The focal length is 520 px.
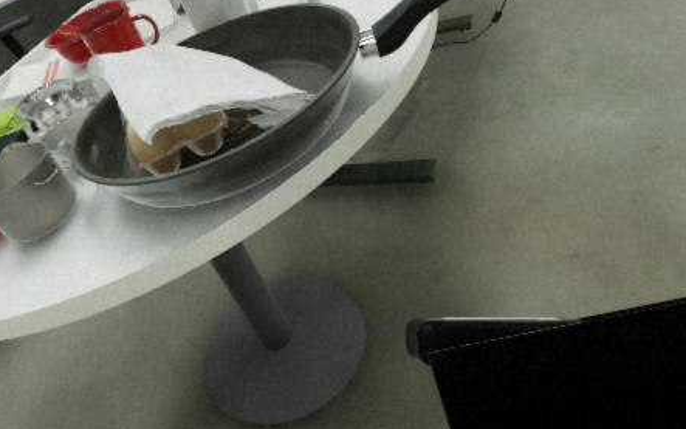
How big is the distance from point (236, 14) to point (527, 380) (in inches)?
22.14

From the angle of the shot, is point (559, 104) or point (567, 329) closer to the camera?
point (567, 329)

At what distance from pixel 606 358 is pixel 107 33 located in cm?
71.3

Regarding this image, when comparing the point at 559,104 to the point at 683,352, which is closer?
the point at 683,352

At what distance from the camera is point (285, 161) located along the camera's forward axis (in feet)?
1.435

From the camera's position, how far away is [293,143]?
1.390 ft

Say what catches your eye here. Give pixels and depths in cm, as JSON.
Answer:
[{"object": "red mug", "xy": [106, 30], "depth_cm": 69.8}, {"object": "white cloth", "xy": [174, 89], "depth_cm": 41.7}]

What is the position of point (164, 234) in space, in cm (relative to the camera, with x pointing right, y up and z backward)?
(-16.4, -1.8, -43.4)

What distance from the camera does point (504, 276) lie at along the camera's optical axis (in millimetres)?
1227

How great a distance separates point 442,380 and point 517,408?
0.058 metres

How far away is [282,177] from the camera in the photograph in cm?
45.0

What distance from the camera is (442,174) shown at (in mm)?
1527

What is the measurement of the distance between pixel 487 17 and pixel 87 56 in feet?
5.521

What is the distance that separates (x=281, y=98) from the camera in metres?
0.448

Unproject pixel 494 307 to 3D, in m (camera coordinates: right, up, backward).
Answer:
(0.291, -0.195, -1.174)

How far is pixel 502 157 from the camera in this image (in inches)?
59.66

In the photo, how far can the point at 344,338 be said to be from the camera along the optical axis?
1176 millimetres
